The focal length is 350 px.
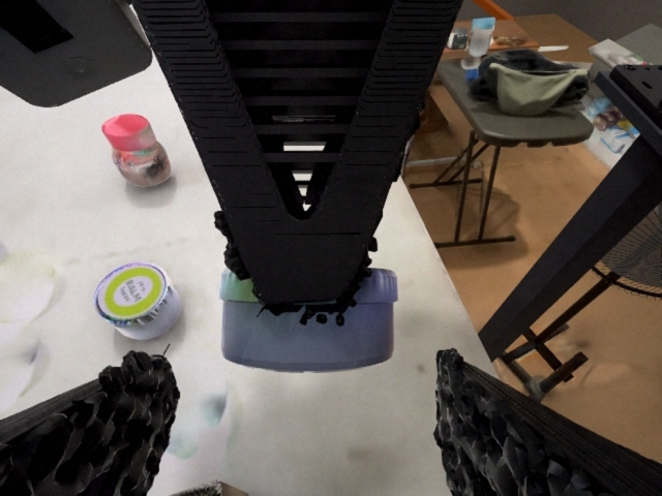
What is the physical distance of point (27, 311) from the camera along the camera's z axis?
222 mm

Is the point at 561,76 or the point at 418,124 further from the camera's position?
the point at 561,76

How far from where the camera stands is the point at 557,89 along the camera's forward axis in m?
1.27

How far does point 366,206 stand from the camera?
0.191ft

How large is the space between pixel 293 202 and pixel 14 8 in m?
0.12

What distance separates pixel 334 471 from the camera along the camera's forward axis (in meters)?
0.17

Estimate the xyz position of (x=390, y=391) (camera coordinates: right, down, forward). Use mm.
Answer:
(33, 79, 196)

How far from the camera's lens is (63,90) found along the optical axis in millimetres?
112

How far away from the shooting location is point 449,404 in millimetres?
68

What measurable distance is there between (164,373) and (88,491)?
2.1 centimetres

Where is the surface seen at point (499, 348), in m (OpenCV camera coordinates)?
(0.344, 0.206, 0.726)

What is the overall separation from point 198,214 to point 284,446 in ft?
0.58

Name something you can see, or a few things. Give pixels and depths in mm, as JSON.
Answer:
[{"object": "pink capped bottle", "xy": [154, 158], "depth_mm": 274}, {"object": "blue round container", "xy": [287, 349], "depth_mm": 62}, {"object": "grey folding table", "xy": [500, 122], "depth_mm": 1320}, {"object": "green cloth pouch", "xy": [514, 96], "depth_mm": 1289}]

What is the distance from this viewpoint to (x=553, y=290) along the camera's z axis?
54.4 centimetres

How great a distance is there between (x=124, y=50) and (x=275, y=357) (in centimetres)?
10.6

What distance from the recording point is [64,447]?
0.05 m

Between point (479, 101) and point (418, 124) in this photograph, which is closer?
point (418, 124)

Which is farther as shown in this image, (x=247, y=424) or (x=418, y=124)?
(x=247, y=424)
